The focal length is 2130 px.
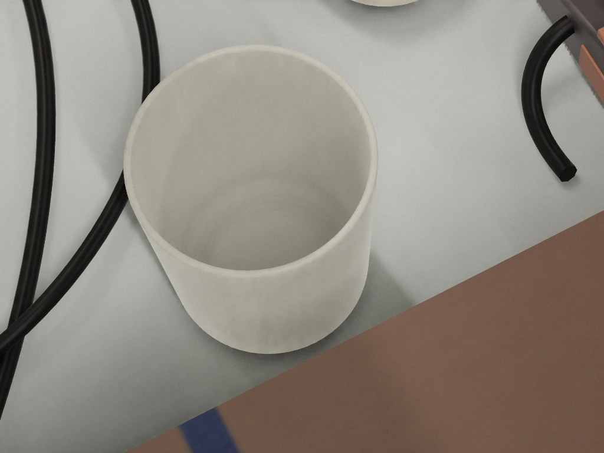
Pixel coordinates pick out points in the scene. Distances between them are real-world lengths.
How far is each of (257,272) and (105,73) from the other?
0.135 meters

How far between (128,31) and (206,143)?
0.246 ft

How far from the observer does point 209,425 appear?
0.499 meters

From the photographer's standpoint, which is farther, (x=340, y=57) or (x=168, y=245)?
(x=340, y=57)

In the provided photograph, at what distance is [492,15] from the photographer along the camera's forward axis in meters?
0.625

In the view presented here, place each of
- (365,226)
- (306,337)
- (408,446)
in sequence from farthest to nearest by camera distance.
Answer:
(306,337) → (365,226) → (408,446)

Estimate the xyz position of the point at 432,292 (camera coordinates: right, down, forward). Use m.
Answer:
(0.036, 0.018, 0.593)

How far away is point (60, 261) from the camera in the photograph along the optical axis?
60.3cm

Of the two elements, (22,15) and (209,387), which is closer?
(209,387)

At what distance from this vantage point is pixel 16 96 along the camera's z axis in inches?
24.55

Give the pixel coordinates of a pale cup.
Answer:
(261, 270)

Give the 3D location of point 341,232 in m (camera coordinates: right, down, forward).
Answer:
(0.010, 0.001, 0.514)

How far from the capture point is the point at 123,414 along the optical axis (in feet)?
1.918

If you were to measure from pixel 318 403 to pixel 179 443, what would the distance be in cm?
3.4

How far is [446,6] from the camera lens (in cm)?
62.7

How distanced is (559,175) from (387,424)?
130 mm

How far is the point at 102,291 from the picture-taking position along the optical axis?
59.9 cm

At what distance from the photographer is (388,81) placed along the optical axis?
618 millimetres
